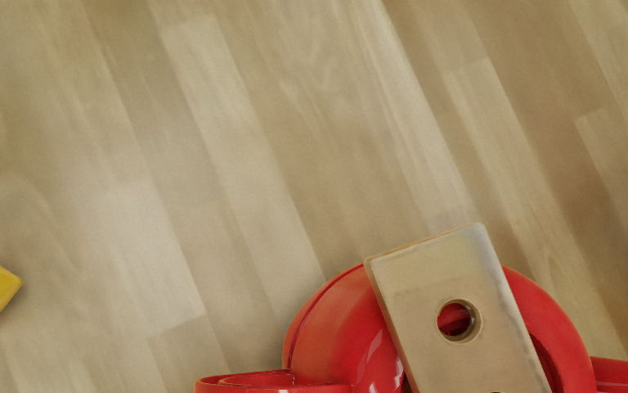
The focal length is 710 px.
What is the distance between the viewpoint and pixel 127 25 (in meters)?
0.318

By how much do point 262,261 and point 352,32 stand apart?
0.117 meters

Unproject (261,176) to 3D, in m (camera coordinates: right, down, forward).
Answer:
(-0.024, -0.009, 0.316)

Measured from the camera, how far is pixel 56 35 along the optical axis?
312mm

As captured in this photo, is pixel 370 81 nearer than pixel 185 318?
No

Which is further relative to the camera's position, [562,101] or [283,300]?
[562,101]

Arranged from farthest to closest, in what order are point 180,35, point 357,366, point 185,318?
point 180,35 > point 185,318 > point 357,366

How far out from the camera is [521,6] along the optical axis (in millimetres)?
353

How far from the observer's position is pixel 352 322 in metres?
0.240

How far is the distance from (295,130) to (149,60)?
0.238 feet

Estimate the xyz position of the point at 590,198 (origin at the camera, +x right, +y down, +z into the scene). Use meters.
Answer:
(0.134, 0.001, 0.341)

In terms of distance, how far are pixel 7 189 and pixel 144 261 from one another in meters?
0.064

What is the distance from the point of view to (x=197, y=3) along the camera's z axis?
325mm

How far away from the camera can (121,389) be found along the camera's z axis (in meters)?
0.291

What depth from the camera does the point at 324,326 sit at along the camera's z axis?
0.859ft

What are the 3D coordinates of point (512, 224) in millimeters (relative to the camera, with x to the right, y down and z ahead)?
(93, 13, 332)

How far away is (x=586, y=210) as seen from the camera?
34.0cm

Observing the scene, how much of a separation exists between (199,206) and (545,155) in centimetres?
16.7

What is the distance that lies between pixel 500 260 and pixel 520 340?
10.8 centimetres

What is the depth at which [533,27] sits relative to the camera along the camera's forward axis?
0.352 meters

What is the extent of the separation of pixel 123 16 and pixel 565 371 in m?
0.234

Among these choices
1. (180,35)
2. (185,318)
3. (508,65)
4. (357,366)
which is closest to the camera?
(357,366)

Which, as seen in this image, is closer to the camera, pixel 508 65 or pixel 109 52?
pixel 109 52
